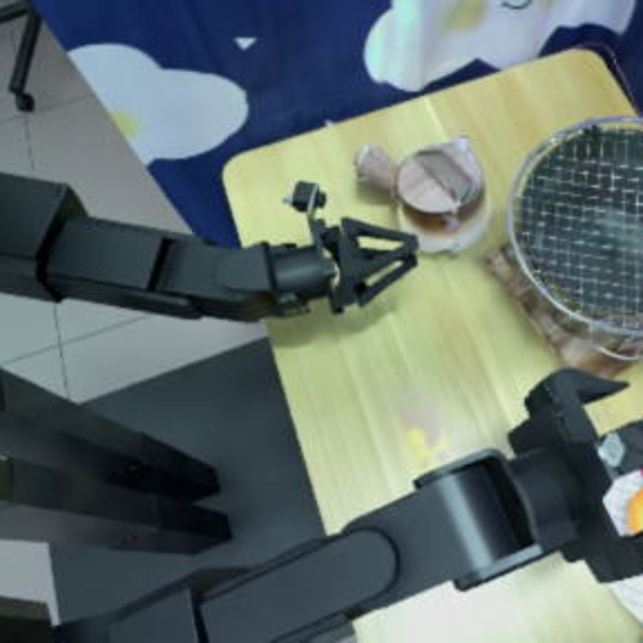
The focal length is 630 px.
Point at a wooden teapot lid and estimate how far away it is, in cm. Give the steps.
Location: (438, 184)
Opposite edges: (395, 180), (477, 180)
Apparent size = 477 - 395 = 82 px
Real size ≈ 9.7 cm
Distance = focal length · real size / apparent size = 630 · 9.7 / 82 = 74.5 cm
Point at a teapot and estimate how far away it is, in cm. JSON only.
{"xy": [463, 237], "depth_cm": 79.1}
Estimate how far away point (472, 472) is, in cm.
40.3
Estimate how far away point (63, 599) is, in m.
1.168
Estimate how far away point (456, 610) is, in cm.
68.4
